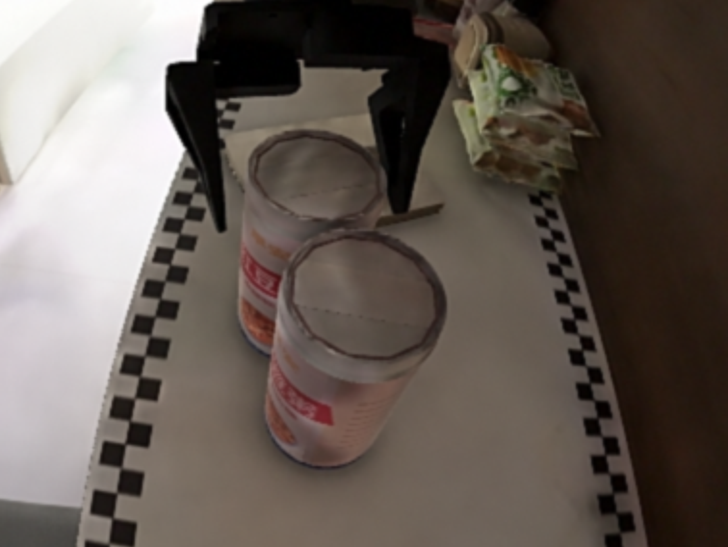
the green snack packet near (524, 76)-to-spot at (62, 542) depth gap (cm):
34.6
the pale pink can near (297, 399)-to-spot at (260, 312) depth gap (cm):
5.9
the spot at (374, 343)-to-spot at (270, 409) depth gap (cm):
6.7
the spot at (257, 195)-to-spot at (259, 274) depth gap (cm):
3.3
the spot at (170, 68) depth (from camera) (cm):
20.4
